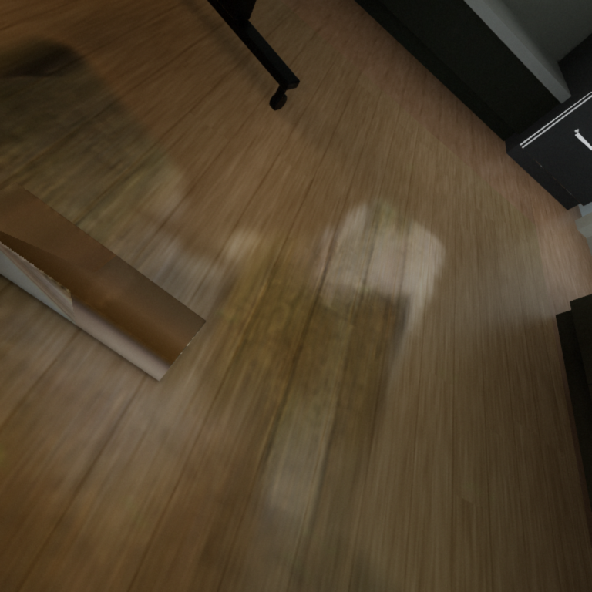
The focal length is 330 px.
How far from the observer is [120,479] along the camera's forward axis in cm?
53.1

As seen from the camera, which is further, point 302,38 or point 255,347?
point 302,38

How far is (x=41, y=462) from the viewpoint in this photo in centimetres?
49.4

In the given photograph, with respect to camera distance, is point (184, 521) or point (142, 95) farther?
point (142, 95)

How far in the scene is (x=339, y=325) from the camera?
0.889 m

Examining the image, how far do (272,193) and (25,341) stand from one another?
686 mm

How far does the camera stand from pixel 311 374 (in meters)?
0.784

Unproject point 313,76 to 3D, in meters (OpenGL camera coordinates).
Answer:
(0.073, 0.922, -1.372)

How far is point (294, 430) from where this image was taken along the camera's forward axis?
0.707 m

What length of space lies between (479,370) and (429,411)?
1.034 ft

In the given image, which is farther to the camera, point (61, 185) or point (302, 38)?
point (302, 38)

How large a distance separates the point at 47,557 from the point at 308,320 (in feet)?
2.044

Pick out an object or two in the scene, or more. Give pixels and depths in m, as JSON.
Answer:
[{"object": "brown carton", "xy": [38, 234], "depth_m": 0.485}]

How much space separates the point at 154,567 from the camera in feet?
1.665

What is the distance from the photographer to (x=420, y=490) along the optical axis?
0.800 metres

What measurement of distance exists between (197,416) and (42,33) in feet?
3.275

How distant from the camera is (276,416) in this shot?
700 mm

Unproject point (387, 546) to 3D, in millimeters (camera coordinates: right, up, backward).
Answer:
(196, -540, -702)
